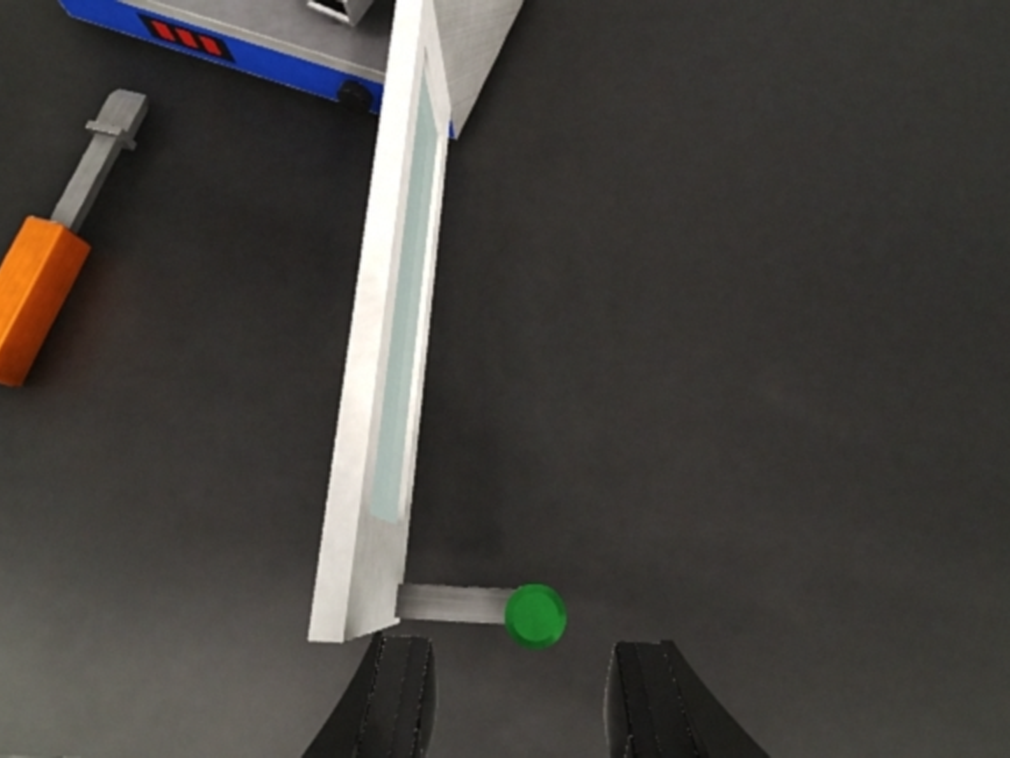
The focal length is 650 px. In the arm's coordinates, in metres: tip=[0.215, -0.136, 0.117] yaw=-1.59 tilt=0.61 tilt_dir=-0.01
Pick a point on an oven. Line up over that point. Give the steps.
Oven: pixel (362, 67)
Spot straight below the gripper: (524, 632)
Error right in the image ≈ -0.067 m
Error up in the image ≈ 0.219 m
Image right, in the arm's axes = (cos(yaw), sin(yaw)) = (cos(-1.59), sin(-1.59)) = (-0.019, -1.000)
Image up, in the arm's axes = (-sin(yaw), cos(yaw)) = (1.000, -0.019)
Move = error right × image right + error up × image up = -0.067 × (-0.019, -1.000) + 0.219 × (1.000, -0.019) = (0.220, 0.063) m
New position = tip + move = (0.215, -0.136) + (0.220, 0.063) = (0.435, -0.073) m
Distance to move = √(0.220² + 0.063²) = 0.229 m
Already lined up (within 0.02 m)? 0.229 ≥ 0.02, so no
